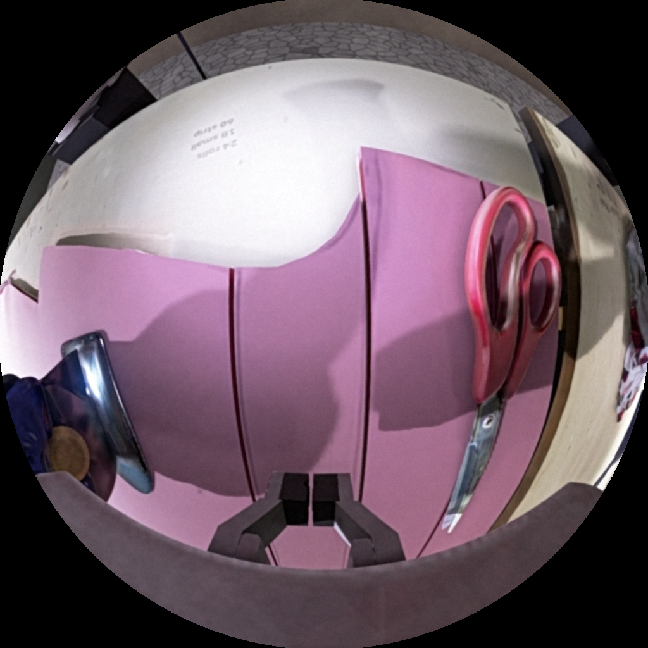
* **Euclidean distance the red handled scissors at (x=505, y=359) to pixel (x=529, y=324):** 2.6 centimetres
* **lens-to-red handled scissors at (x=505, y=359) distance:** 8.9 centimetres
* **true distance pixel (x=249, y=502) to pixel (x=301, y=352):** 12.0 centimetres
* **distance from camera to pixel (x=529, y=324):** 8.6 centimetres
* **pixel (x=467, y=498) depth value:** 11.1 centimetres
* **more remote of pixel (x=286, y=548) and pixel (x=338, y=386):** Pixel (x=286, y=548)
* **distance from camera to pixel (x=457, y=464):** 11.0 centimetres
